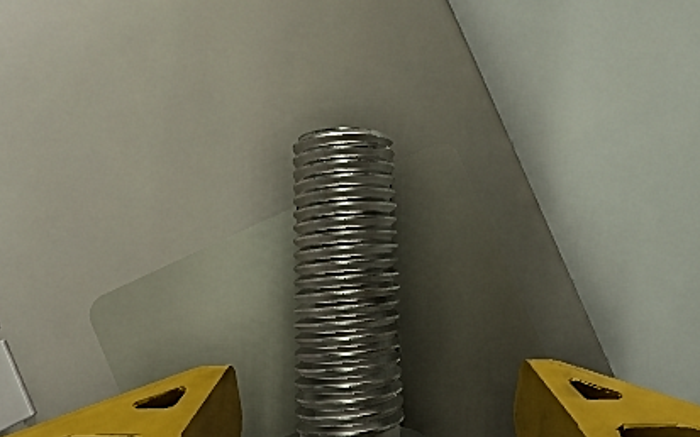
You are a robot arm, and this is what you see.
camera range to the surface at [16, 58] ... 11 centimetres
camera range to the large steel bolt at [341, 319] ... 9 centimetres
camera range to the surface at [466, 402] ... 11 centimetres
camera range to the surface at [97, 348] ... 11 centimetres
camera range to the surface at [363, 368] ... 9 centimetres
camera range to the surface at [548, 149] ... 13 centimetres
camera range to the surface at [250, 387] ... 11 centimetres
